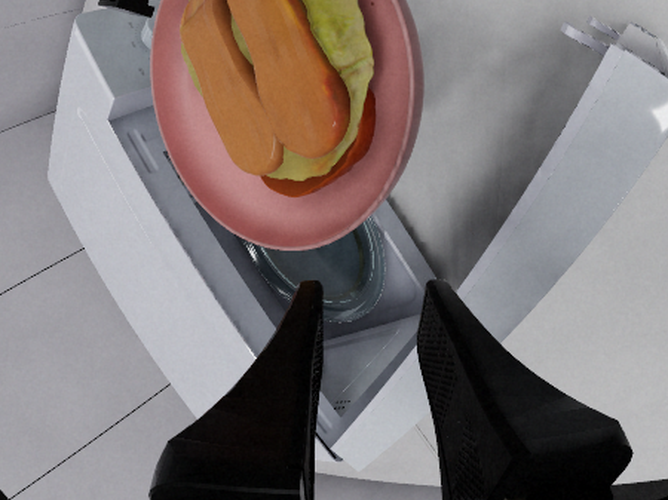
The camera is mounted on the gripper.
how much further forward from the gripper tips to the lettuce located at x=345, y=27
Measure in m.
0.138
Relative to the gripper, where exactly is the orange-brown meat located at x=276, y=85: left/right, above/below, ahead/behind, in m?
0.041 left, then 0.032 up, then 0.145 forward
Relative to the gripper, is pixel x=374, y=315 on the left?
nope
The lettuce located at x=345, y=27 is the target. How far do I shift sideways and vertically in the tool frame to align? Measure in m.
0.004 left, then 0.064 up
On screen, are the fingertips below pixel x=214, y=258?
yep
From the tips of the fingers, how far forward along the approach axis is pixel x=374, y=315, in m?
0.324
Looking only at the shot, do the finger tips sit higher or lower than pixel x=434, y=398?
higher
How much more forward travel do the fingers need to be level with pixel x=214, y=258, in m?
0.197
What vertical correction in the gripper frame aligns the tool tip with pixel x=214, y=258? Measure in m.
0.120 down
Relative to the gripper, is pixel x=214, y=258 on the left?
yep
